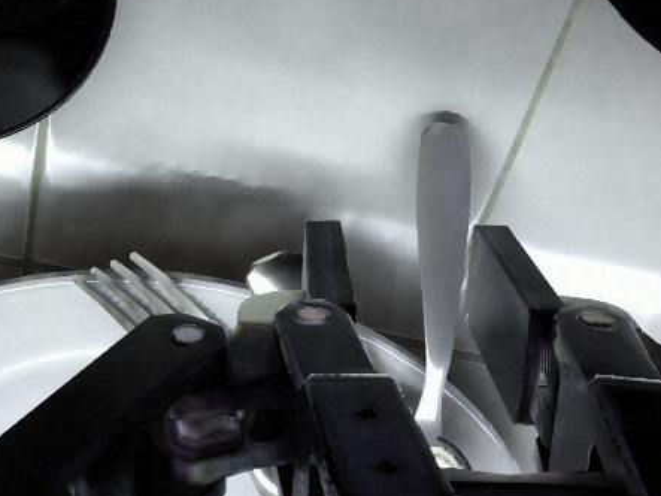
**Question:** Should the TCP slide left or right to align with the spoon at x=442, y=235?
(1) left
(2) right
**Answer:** (2) right

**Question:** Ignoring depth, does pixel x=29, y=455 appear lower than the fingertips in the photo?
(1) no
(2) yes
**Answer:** (2) yes

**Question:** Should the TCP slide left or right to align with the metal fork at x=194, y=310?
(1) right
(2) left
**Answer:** (2) left

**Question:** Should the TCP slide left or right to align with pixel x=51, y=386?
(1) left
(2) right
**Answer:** (1) left

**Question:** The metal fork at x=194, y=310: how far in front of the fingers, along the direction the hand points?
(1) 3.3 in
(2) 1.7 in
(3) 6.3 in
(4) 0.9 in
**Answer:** (4) 0.9 in

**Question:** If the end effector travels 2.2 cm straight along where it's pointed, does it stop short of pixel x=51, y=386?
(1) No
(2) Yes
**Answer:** (2) Yes

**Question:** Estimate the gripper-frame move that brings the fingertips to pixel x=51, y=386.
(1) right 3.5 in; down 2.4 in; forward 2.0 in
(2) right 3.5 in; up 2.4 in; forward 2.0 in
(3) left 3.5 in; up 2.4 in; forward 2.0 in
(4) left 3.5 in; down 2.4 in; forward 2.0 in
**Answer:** (4) left 3.5 in; down 2.4 in; forward 2.0 in

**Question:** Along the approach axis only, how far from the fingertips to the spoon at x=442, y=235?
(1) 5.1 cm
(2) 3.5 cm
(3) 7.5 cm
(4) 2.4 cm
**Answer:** (4) 2.4 cm

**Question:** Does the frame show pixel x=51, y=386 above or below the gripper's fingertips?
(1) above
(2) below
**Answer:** (2) below

